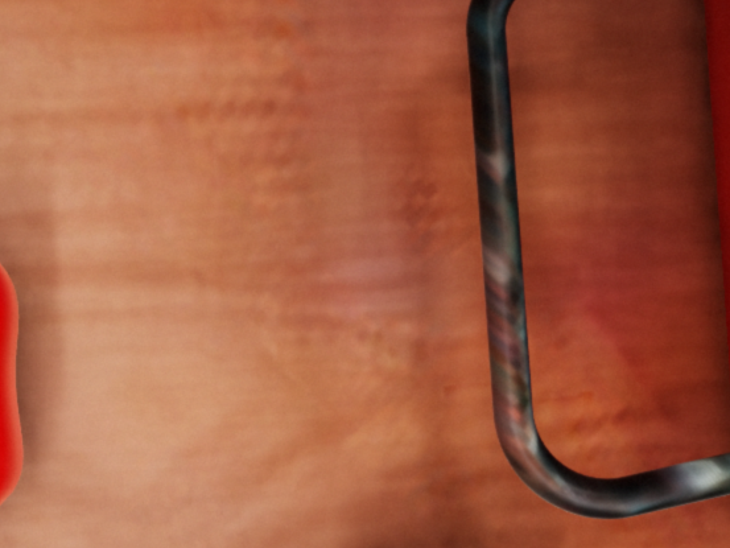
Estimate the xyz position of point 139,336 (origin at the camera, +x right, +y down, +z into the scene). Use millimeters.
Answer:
(-47, 13, 261)

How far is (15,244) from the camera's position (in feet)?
0.85

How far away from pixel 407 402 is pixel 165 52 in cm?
8.9

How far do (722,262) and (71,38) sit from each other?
14.7 centimetres

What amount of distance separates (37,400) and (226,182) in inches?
2.33

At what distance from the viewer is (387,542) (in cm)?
26.4

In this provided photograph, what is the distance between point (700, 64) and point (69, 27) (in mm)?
136

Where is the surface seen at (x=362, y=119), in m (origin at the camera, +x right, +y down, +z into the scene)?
(-0.001, -0.033, 0.267)

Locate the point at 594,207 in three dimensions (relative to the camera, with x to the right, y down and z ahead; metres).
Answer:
(0.050, -0.014, 0.271)

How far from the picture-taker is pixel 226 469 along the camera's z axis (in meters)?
0.26

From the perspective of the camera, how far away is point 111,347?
26.1 centimetres

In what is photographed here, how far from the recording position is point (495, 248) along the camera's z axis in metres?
0.23

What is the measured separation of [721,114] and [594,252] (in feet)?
0.13

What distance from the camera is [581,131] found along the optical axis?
10.70 inches

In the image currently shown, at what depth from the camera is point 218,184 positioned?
0.26 m

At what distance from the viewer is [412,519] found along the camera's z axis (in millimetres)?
265

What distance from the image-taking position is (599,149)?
0.892ft

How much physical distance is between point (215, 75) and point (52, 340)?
0.06 metres
